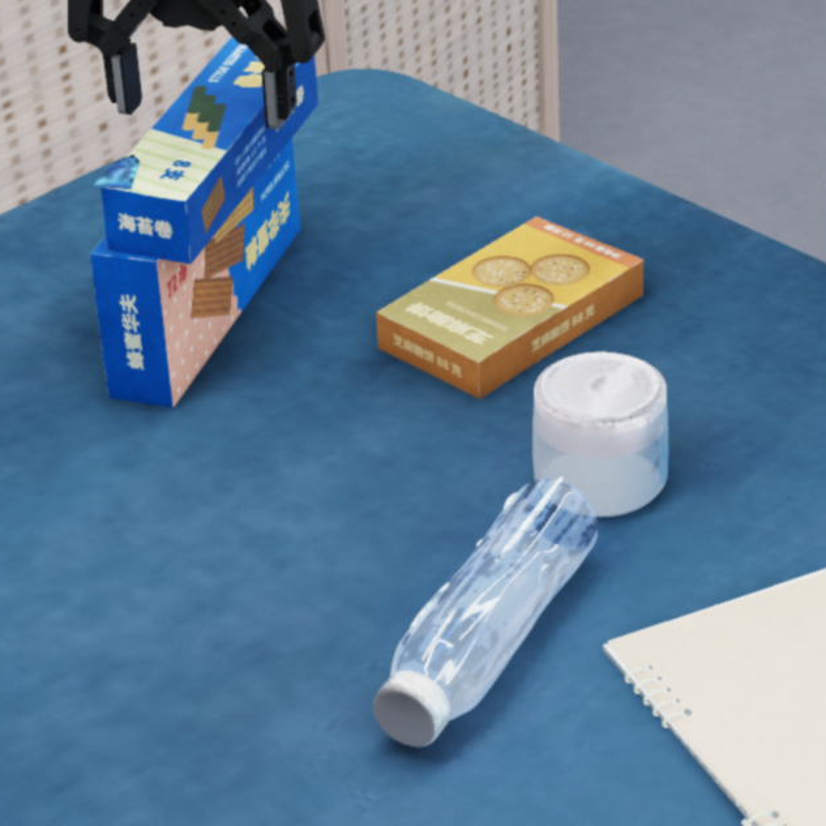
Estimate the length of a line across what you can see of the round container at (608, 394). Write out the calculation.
True span ≈ 7.1 cm
Edge pixels: (533, 394), (666, 394)
Span in the image = 666 − 533 = 133 px
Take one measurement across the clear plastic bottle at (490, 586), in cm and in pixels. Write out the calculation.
True span ≈ 4.6 cm
Edge pixels: (463, 566), (536, 620)
Span in the image = √((536 − 463)² + (620 − 566)²) = 91 px
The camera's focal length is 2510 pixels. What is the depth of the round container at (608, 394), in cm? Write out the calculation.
Depth = focal length × true span ÷ span in the image = 2510 × 7.1 ÷ 133 = 134.0 cm
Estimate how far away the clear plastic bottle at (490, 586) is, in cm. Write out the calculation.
Depth = focal length × true span ÷ span in the image = 2510 × 4.6 ÷ 91 = 126.9 cm
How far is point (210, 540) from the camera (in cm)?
135.4
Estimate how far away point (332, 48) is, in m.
2.467
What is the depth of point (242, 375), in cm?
148.5
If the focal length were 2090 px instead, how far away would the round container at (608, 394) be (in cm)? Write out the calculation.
Depth = focal length × true span ÷ span in the image = 2090 × 7.1 ÷ 133 = 111.6 cm
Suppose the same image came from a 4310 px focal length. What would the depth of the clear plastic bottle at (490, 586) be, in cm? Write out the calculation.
Depth = focal length × true span ÷ span in the image = 4310 × 4.6 ÷ 91 = 217.9 cm
